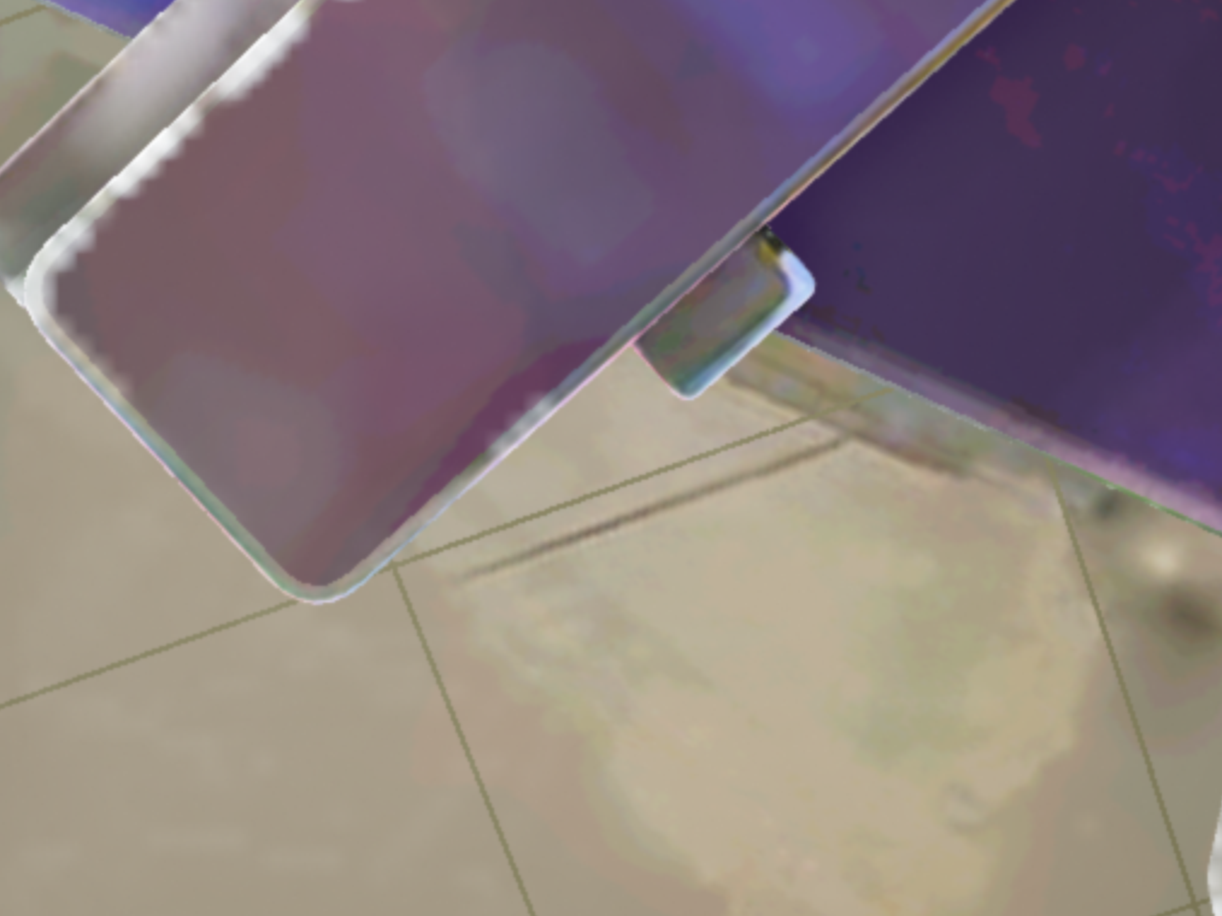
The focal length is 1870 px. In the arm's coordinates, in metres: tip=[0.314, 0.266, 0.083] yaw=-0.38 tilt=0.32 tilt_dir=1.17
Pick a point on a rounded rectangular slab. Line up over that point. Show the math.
Rounded rectangular slab: at (367, 75)
Going straight down, the gripper lands at: (479, 329)
Error right in the picture ~ -0.017 m
Error up in the picture ~ 0.039 m
Picture right, in the arm's axes = (cos(yaw), sin(yaw)) = (cos(-0.38), sin(-0.38)) = (0.929, -0.371)
Picture up, in the arm's axes = (-sin(yaw), cos(yaw)) = (0.371, 0.929)
Move = error right * picture right + error up * picture up = -0.017 * (0.929, -0.371) + 0.039 * (0.371, 0.929) = (-0.001, 0.043) m
New position = tip + move = (0.314, 0.266) + (-0.001, 0.043) = (0.313, 0.309) m
Distance to move = sqrt((-0.001)**2 + 0.043**2) = 0.043 m
Lined up already (within 0.02 m)? 0.043 >= 0.02, so no
